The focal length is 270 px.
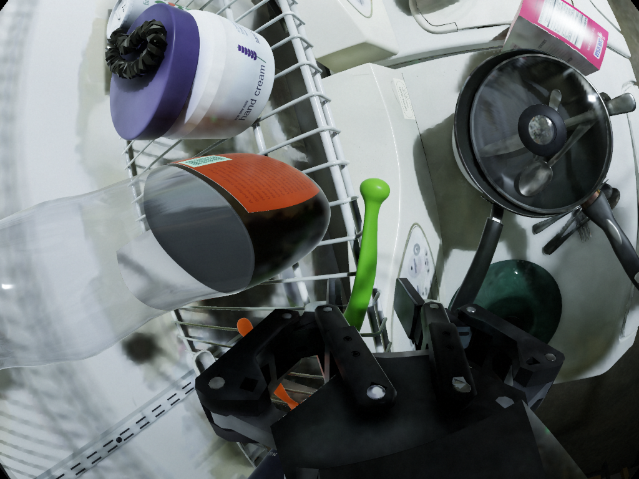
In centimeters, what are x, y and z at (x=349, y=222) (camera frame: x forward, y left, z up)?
(17.8, -2.0, 1.1)

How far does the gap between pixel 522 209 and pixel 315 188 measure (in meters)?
0.27

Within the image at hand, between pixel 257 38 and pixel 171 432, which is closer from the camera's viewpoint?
pixel 257 38

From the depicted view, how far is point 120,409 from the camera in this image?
0.803 ft

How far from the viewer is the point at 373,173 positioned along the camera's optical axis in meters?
0.39

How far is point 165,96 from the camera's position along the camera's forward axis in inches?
4.30

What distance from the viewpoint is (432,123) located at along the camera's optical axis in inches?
15.49

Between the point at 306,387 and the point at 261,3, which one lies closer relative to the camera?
the point at 261,3

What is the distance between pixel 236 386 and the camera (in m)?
0.07

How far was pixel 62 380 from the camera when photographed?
0.19 metres

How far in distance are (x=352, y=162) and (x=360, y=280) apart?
0.901ft

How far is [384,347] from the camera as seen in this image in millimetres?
214

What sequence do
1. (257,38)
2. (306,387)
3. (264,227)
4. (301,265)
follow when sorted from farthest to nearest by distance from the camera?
(301,265), (306,387), (257,38), (264,227)

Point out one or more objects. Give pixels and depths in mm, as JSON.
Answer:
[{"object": "coiled hair tie", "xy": [122, 70], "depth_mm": 103}, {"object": "green plastic utensil", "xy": [360, 296], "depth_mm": 169}, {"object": "purple lidded white jar", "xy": [229, 59], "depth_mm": 126}, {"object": "black pot", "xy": [472, 277], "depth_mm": 307}, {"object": "plastic bottle", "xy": [57, 310], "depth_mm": 46}, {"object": "glass lid", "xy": [535, 105], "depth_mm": 184}]

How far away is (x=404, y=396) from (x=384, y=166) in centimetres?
35.4

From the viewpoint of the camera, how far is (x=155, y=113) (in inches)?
4.46

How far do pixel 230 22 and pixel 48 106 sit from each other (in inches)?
12.87

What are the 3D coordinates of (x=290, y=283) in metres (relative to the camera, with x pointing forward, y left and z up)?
(0.636, 0.069, -0.105)
